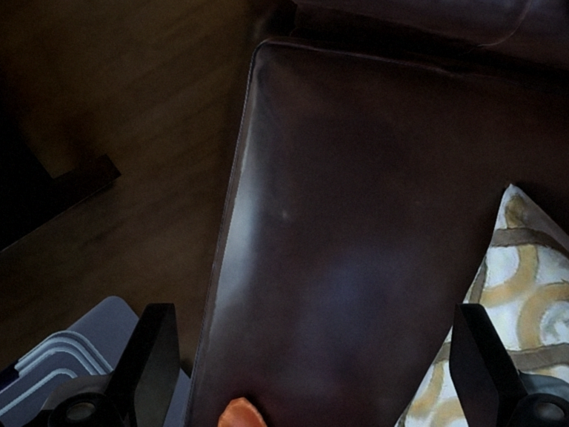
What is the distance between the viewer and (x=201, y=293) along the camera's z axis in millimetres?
1246

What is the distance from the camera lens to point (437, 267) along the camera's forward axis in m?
0.68

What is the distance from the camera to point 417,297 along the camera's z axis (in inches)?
27.25

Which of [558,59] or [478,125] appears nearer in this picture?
[558,59]

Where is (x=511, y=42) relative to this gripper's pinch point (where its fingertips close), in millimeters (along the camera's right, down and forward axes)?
(199, -184, 373)

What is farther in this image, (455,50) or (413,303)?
(455,50)

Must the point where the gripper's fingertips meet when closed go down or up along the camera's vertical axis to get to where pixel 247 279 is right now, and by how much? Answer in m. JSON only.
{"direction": "down", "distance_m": 0.050}

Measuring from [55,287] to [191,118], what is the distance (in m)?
0.45

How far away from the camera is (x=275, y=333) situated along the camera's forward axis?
720 millimetres

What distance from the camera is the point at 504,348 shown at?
0.13 m

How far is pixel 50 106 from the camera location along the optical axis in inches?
45.46

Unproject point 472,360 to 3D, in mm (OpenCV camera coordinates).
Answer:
(43, 34, 135)

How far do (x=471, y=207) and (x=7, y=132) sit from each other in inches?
28.83

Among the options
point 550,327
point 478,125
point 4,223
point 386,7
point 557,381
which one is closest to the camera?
point 557,381

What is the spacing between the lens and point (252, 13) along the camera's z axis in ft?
3.62

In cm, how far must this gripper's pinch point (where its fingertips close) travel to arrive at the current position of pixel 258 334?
57.6

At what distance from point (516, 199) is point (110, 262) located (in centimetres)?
85.3

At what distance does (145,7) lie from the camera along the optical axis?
1105 millimetres

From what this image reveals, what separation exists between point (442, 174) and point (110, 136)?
2.388 feet

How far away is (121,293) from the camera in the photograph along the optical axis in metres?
1.25

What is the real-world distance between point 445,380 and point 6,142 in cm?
76.5

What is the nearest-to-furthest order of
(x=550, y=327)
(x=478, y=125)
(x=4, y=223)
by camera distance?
(x=550, y=327) → (x=478, y=125) → (x=4, y=223)

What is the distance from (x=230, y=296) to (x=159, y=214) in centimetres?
52.5

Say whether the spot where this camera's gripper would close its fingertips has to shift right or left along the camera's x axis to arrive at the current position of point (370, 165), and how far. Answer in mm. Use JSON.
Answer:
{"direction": "right", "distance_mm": 87}

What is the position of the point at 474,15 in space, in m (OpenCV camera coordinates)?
(0.156, -0.162, 0.483)

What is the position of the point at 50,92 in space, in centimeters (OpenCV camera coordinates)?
(-44.1, -22.8, 114.8)

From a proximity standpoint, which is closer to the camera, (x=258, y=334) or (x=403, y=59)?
(x=403, y=59)
